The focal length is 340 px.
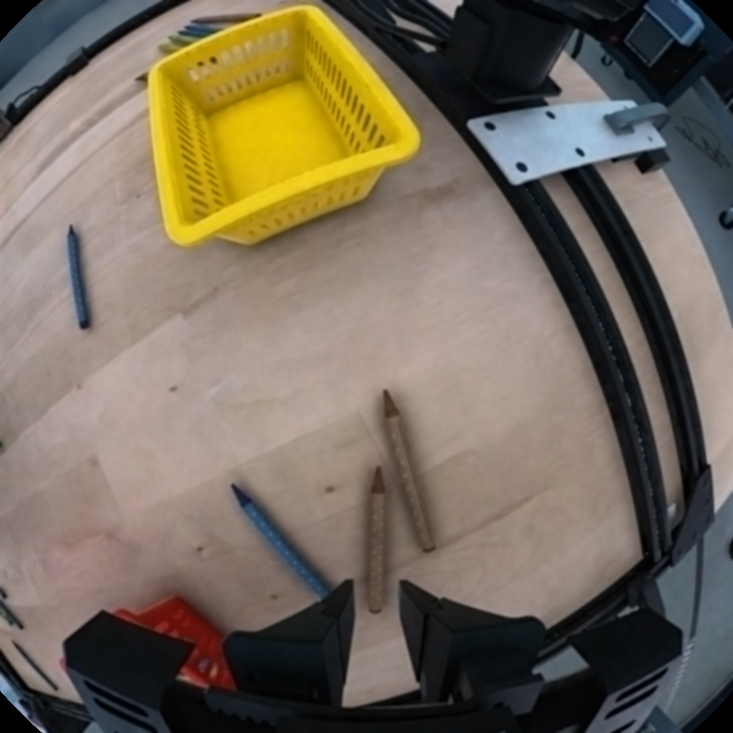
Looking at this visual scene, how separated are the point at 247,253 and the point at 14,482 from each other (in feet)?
0.963

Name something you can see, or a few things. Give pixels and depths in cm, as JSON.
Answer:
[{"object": "blue crayon", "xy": [70, 245], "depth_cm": 16.7}, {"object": "brown crayon", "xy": [379, 573], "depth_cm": 15.8}, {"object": "yellow basket", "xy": [263, 127], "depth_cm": 17.7}]

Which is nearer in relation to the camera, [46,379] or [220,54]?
[220,54]

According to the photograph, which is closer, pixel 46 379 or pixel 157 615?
pixel 157 615

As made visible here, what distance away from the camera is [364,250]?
0.574 feet

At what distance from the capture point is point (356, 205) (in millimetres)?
176

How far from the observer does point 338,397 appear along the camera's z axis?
0.562 feet

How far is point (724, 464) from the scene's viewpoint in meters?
0.169

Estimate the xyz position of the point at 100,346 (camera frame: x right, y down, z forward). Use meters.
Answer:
(-0.173, -0.013, 0.172)

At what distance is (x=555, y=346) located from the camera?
173 mm

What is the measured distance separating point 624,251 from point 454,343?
0.132 meters

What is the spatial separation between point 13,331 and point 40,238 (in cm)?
8.2

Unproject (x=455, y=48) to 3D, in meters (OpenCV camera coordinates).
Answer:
(0.051, -0.181, 0.126)

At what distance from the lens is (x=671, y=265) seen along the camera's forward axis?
176 mm

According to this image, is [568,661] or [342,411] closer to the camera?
[342,411]

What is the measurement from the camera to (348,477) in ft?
0.555

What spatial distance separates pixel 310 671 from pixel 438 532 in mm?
118

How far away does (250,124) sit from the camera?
177mm
